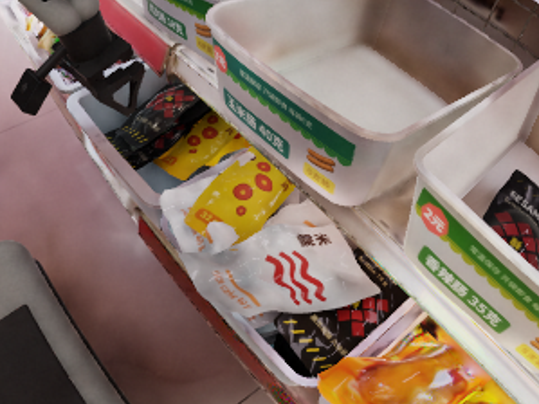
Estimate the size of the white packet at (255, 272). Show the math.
True size ≈ 17.7 cm
Edge pixels: (192, 279), (356, 261)
Apparent size = √((356 - 192)² + (279 - 261)²) = 165 px
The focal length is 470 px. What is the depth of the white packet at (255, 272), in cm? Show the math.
Distance from the camera = focal length · true size / apparent size = 470 · 17.7 / 165 = 50.4 cm
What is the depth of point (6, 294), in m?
0.52
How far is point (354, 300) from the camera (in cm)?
48.1
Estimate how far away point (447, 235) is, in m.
0.31
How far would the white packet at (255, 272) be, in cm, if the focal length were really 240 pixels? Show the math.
Distance from the camera = focal length · true size / apparent size = 240 · 17.7 / 165 = 25.7 cm
